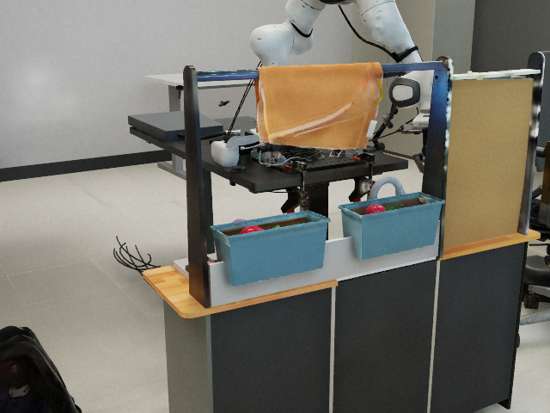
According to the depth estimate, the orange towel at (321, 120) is one hundred fifty-three centimetres from the camera.
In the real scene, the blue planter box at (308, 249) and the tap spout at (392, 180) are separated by thirty-four centimetres, point to point.
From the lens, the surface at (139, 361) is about two hundred forty-one centimetres away.
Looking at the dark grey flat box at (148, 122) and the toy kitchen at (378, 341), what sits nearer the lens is the toy kitchen.
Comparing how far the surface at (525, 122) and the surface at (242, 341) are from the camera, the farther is the surface at (525, 122).
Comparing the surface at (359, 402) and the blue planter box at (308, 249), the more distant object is the surface at (359, 402).
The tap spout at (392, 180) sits one hundred seventy-three centimetres from the camera.
